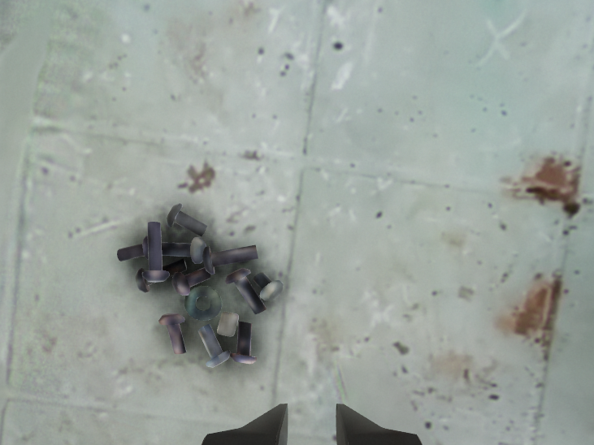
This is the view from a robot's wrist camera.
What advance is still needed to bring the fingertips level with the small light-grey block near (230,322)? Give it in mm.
Still 54 millimeters.
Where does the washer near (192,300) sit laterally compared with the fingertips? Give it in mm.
42 millimeters left, roughly.
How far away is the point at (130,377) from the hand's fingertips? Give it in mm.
Close to 88 millimeters.
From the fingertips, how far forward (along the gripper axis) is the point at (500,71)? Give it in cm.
It's 6.2 centimeters.
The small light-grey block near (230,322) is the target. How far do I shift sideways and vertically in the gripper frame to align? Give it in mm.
Shift 28 millimeters left and 11 millimeters up.
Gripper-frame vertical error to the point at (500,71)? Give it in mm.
Go 98 millimeters up.
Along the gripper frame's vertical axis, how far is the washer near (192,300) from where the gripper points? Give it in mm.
You'd move 19 millimeters up.
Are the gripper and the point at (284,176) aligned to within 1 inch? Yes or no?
No
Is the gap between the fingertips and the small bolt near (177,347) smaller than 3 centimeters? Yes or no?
No
